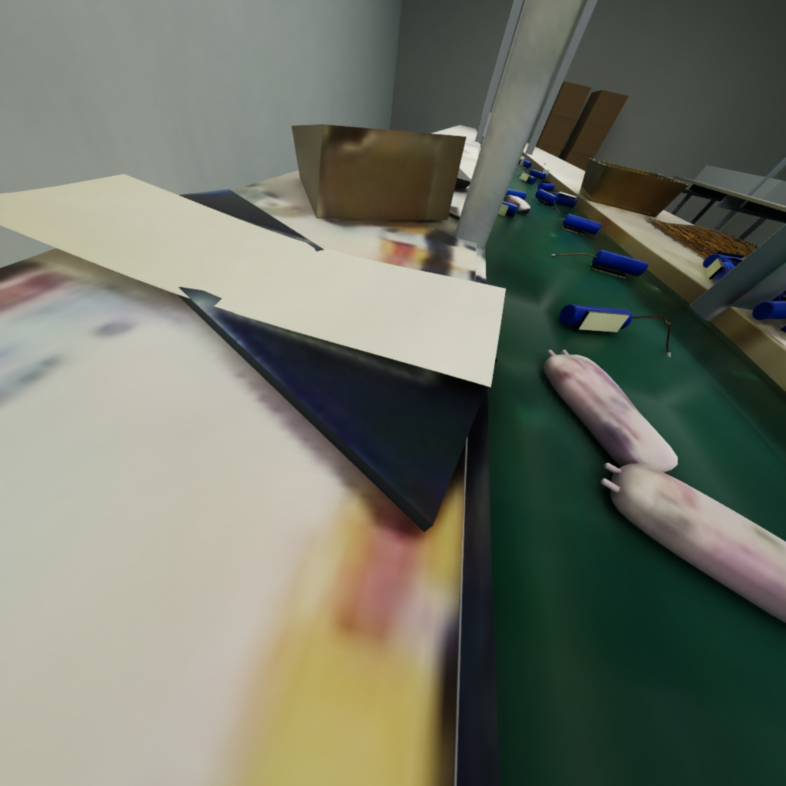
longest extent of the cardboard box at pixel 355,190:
205 mm
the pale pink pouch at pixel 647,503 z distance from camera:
112 mm
